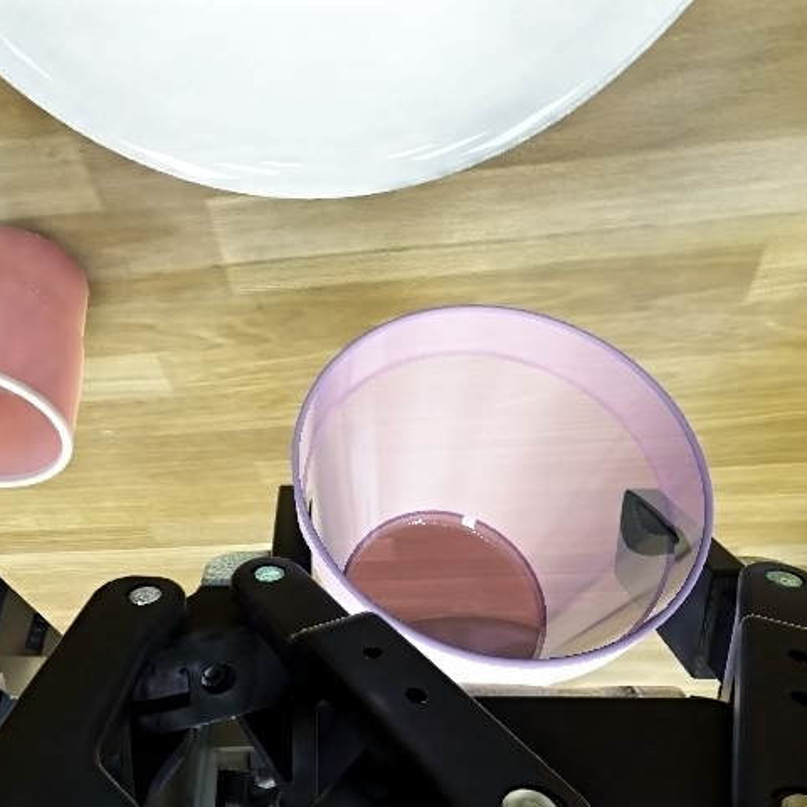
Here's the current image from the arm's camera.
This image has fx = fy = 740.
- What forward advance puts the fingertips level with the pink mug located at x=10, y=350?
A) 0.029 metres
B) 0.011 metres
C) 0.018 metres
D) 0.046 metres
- D) 0.046 metres
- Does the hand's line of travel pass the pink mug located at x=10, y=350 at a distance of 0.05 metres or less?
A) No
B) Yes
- A) No
